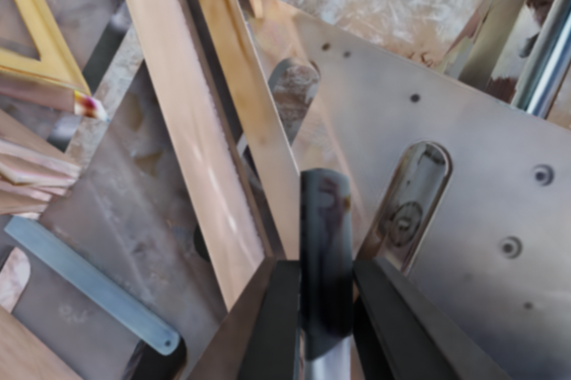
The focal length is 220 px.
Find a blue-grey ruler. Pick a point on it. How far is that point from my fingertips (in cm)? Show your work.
Where the fingertips would meet: at (325, 292), depth ≈ 6.8 cm
Blue-grey ruler: at (149, 320), depth ≈ 17.5 cm
Ahead = object depth - fingertip depth = 17.5 - 6.8 = 10.7 cm
Right of the fingertips ≈ -13.2 cm
Down from the fingertips ≈ 7.9 cm
Total distance = √(ahead² + right² + down²) = √(10.7² + (-13.2)² + 7.9²) = 18.7 cm
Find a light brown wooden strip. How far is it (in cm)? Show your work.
Position in the image: (213, 147)
Opposite edges: (172, 144), (228, 125)
Apparent span = √((228 - 172)² + (144 - 125)²) = 59 px
Actual span ≈ 4.2 cm
Distance from the camera = focal length × actual span / apparent span = 220 × 4.2 / 59 = 15.7 cm
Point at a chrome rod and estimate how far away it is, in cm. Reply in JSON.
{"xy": [566, 26], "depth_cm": 26.0}
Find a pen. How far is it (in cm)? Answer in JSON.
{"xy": [317, 285], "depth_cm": 6.0}
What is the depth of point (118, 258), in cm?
17.9
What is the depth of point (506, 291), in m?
0.174
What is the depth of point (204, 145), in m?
0.151
